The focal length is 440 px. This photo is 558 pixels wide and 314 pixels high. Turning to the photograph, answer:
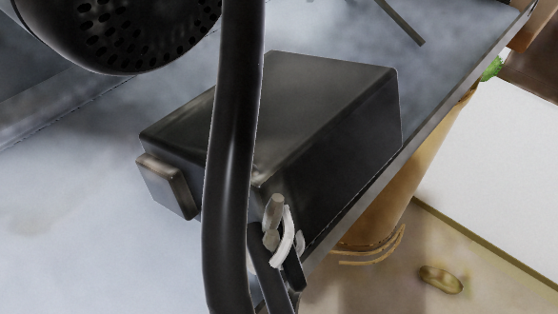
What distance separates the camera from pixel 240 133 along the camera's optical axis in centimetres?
6.8

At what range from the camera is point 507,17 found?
336 mm

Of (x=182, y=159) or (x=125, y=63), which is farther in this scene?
(x=125, y=63)

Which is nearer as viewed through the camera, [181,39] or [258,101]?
[258,101]

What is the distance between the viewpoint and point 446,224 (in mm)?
1347

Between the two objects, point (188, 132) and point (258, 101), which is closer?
point (258, 101)

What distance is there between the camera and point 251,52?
69 millimetres

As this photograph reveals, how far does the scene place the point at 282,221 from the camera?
0.143 m

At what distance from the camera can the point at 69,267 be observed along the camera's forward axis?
0.183m

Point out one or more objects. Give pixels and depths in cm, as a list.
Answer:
- hex key (408, 29): 29.3 cm
- thick black cable (245, 85): 6.8 cm

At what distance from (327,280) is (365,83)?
1.099 meters

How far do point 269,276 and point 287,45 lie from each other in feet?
0.636

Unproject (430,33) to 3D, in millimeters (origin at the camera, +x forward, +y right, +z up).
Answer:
(315, 108, 88)

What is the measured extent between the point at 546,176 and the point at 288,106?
3.500 ft

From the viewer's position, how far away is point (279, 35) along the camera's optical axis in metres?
0.300

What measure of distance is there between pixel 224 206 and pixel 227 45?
0.025 metres

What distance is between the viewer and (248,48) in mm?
69

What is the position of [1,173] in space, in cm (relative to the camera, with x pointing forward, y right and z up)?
(21.0, -13.3, -0.8)
